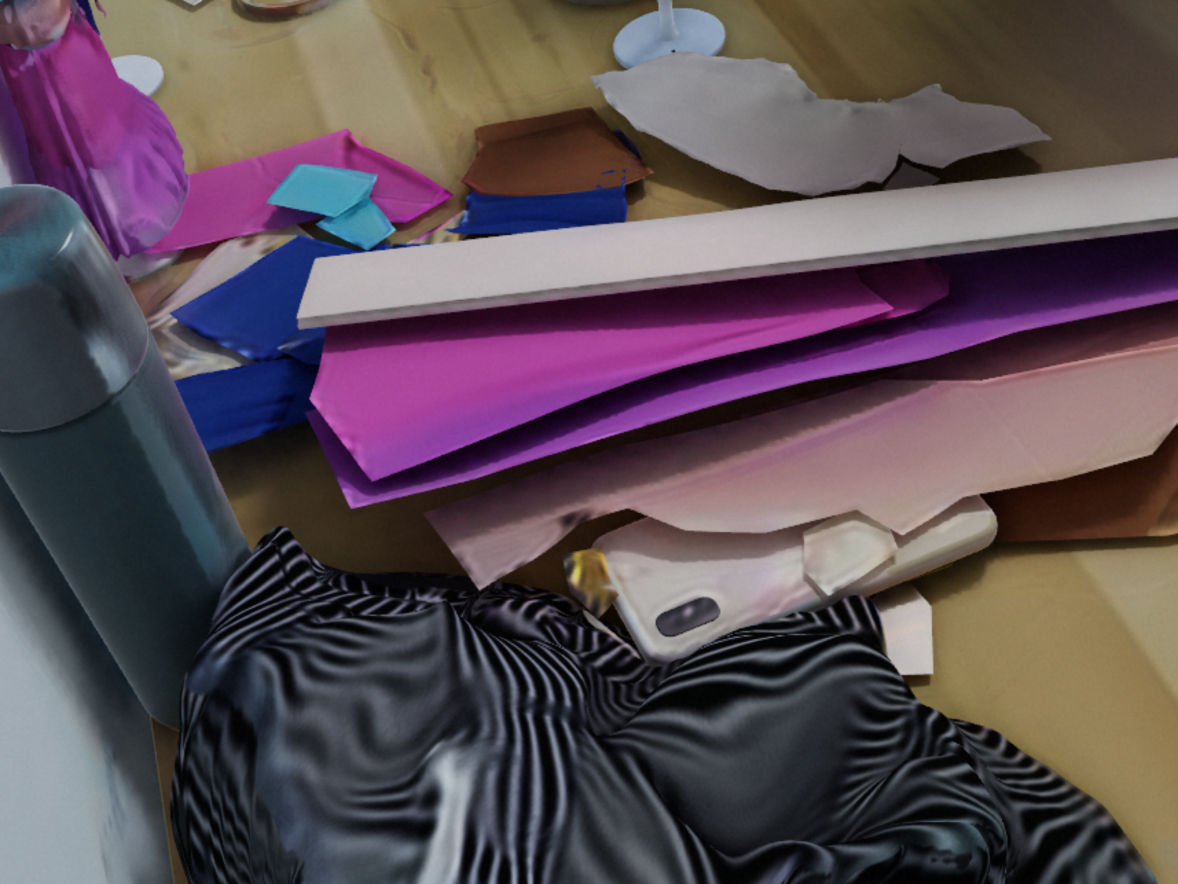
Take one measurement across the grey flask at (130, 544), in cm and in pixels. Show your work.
Physical size ~ 6.5 cm
Edges: (64, 577), (226, 498)
Size in the image = sqrt((226 - 64)**2 + (577 - 498)**2) = 180 px
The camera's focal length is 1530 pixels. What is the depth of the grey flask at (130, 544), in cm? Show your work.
Depth = focal length * physical size / size in the image = 1530 * 6.5 / 180 = 55.2 cm
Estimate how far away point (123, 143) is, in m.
0.751
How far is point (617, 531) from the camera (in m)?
0.623
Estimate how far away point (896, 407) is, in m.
0.627
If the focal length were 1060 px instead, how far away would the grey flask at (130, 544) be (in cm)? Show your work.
Depth = focal length * physical size / size in the image = 1060 * 6.5 / 180 = 38.3 cm
